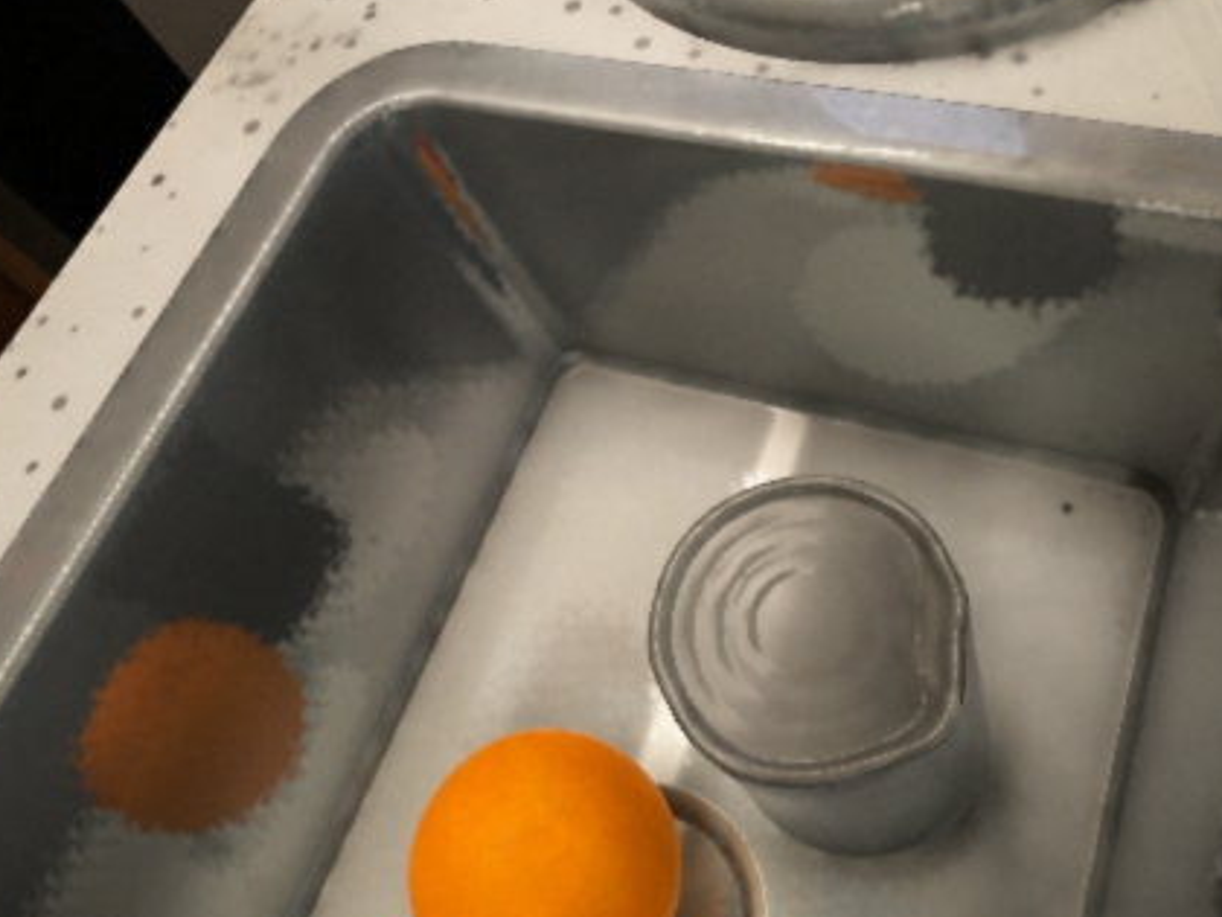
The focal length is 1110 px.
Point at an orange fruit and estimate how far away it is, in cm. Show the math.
Position in the image: (516, 874)
Edges: (408, 867), (680, 867)
Size in pixels = 680 - 408 = 272 px
Actual size ≈ 4.1 cm
Distance from the camera = focal length * actual size / size in pixels = 1110 * 4.1 / 272 = 16.7 cm
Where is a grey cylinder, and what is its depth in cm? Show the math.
Position in the image: (862, 755)
Edges: (688, 739), (968, 599)
Size in pixels = sqrt((968 - 688)^2 + (739 - 599)^2) = 313 px
Actual size ≈ 4.0 cm
Distance from the camera = focal length * actual size / size in pixels = 1110 * 4.0 / 313 = 14.2 cm
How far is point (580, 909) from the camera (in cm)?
15.7
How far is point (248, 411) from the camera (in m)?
0.182
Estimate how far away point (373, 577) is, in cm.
20.6
